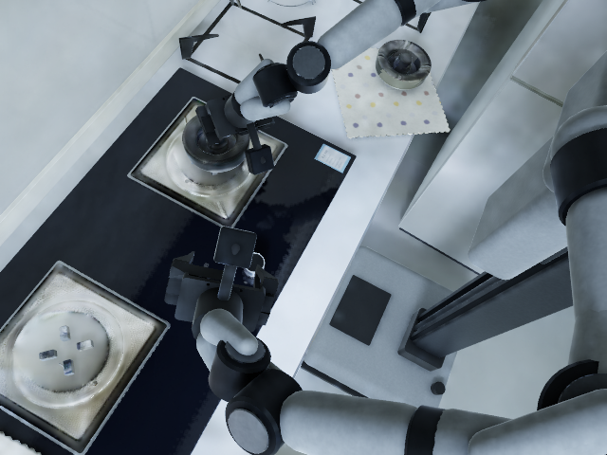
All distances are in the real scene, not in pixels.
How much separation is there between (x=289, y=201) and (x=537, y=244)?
0.436m

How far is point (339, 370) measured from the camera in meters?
1.489

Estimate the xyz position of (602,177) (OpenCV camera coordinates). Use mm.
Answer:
(249, -41, 387)

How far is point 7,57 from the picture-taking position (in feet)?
2.121

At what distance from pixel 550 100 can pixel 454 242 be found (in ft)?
2.485

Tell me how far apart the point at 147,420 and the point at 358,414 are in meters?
0.460

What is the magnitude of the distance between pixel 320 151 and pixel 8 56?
1.803 ft

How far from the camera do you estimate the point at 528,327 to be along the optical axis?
1.836 metres

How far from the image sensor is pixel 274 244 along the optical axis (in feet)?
2.823

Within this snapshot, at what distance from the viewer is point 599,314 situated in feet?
1.125

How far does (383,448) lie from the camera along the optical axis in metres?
0.360

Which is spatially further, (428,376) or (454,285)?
(454,285)

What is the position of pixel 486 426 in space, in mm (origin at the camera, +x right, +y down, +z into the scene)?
(133, 144, 337)

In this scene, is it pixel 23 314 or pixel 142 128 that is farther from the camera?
pixel 142 128

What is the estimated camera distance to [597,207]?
1.254ft

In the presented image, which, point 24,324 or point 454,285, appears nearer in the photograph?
point 24,324

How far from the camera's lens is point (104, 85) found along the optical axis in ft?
2.877
